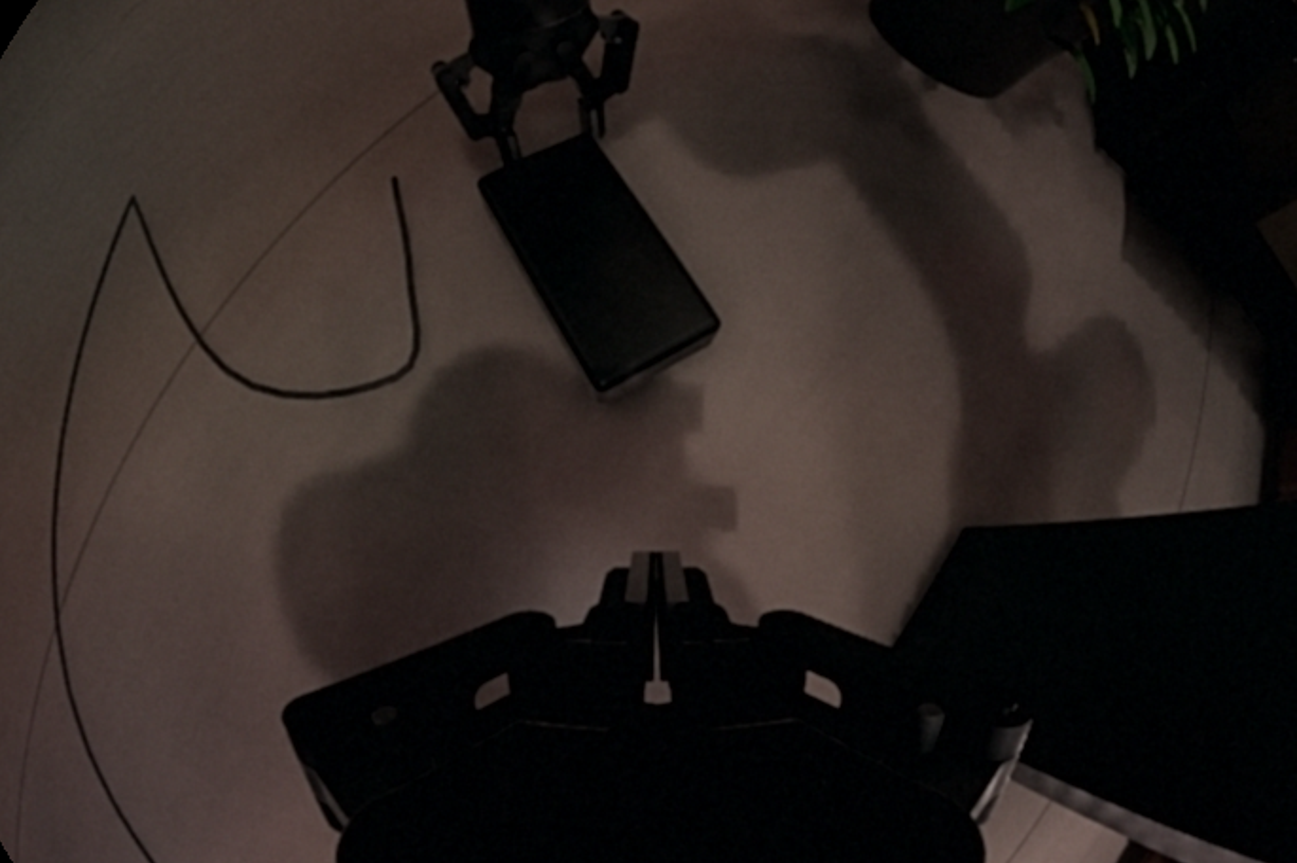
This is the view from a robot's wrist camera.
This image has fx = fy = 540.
How wide is the power brick at (582, 243), so I know how far to open the claw? Round it. 9 centimetres
Tell me how far into the scene the power brick at (582, 243) sits, measured from the camera. Round it. 32 centimetres
